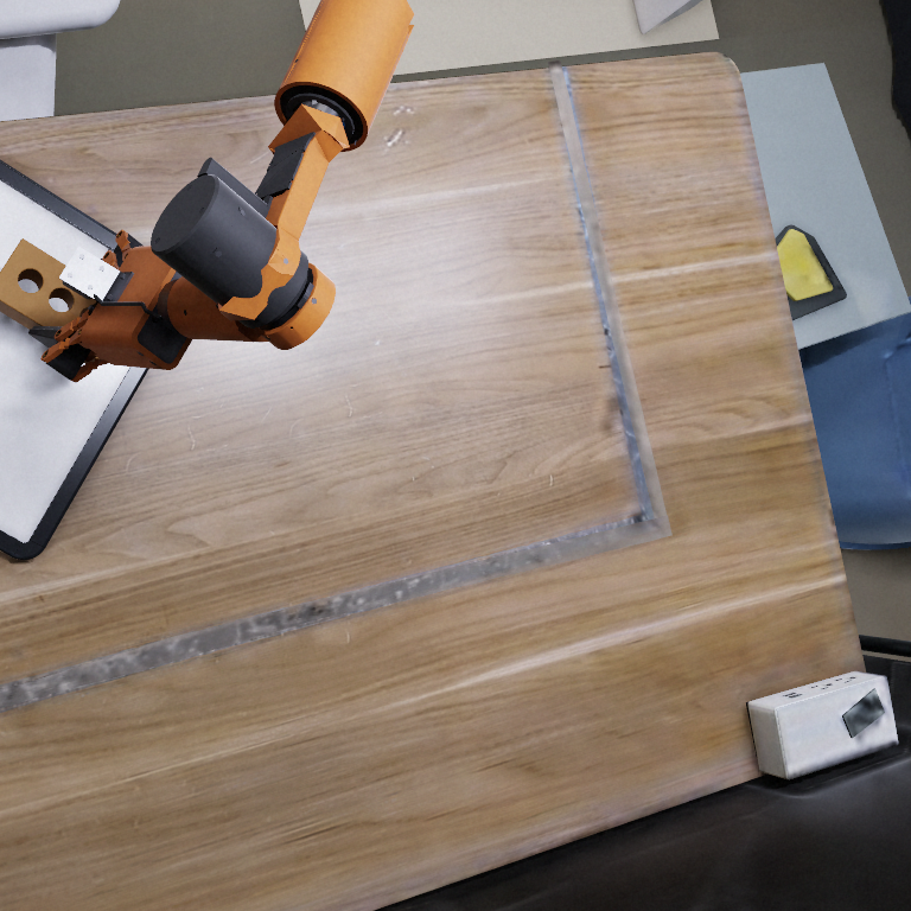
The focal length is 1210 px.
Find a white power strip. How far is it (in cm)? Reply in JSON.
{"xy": [795, 741], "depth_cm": 116.8}
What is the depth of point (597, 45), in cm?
224.4
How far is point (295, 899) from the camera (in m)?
1.047
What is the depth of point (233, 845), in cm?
103.4
